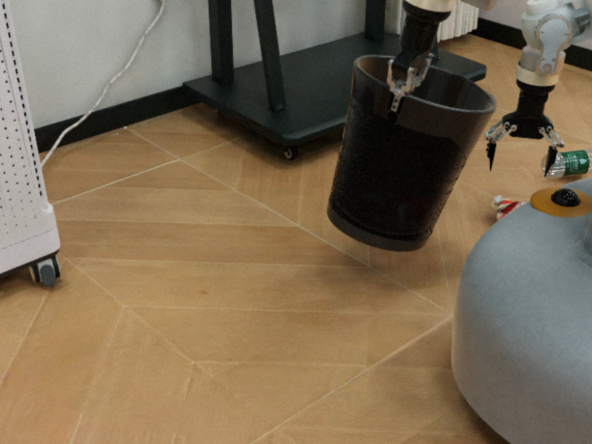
depth at point (64, 128) - 1.95 m
the dark container at (433, 114) distance to camera - 1.23 m
distance camera to the black trash bin at (374, 192) - 1.32 m
the white cable at (129, 63) observed depth - 1.98 m
point (10, 381) depth (from camera) - 1.26 m
distance from the black trash bin at (374, 192) to the clear plastic bottle at (569, 163) - 0.69 m
the clear plastic bottle at (569, 163) camera range - 1.81 m
point (476, 269) or the black tv stand at (274, 98) farther away - The black tv stand at (274, 98)
